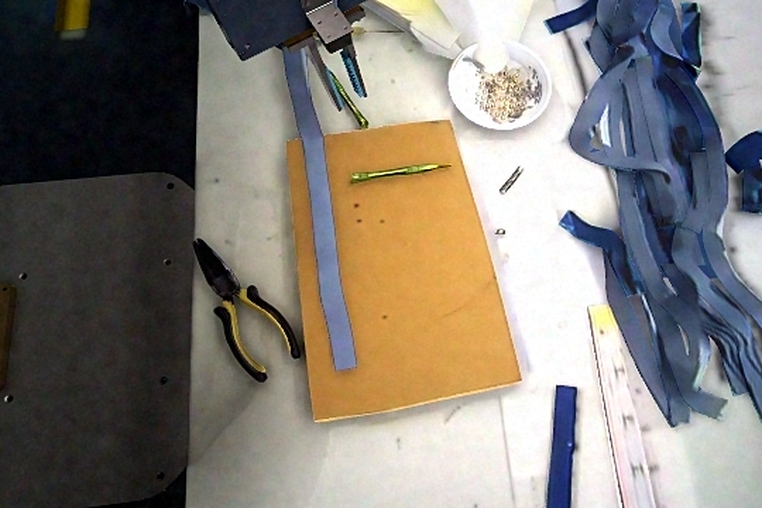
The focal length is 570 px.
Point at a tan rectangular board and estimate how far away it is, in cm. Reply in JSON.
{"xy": [435, 249], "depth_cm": 55.2}
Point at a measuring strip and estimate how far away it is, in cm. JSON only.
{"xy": [604, 349], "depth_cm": 54.5}
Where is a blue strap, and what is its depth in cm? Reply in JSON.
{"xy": [297, 82], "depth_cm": 60.3}
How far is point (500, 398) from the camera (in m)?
0.53
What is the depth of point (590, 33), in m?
0.67
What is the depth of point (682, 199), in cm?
58.4
